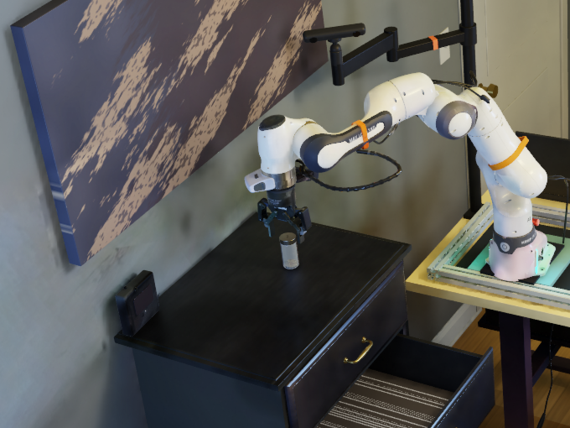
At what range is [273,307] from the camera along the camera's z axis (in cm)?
350.0

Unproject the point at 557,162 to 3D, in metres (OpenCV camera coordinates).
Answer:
(0.856, -0.162, 4.292)

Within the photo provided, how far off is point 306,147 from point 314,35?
483mm

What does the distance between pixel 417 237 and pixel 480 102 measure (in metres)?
1.293

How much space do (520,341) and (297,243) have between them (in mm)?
795

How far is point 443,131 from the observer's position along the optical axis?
356.5cm

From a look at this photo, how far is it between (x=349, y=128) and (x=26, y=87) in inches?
33.33

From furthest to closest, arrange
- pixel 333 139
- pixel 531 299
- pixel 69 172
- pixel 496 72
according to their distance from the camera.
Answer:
pixel 496 72
pixel 531 299
pixel 333 139
pixel 69 172

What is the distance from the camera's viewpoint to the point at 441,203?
498.7cm

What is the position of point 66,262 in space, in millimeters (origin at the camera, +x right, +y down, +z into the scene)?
(-519, 115, 3266)

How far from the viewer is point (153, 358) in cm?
346.8

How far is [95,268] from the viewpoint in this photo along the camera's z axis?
3362 millimetres

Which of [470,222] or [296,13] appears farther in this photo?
[470,222]

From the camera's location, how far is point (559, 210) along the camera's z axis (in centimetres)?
426.7

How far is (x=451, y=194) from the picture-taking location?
504.6 centimetres

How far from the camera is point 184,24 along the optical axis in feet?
11.195

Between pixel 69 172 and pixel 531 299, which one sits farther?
pixel 531 299
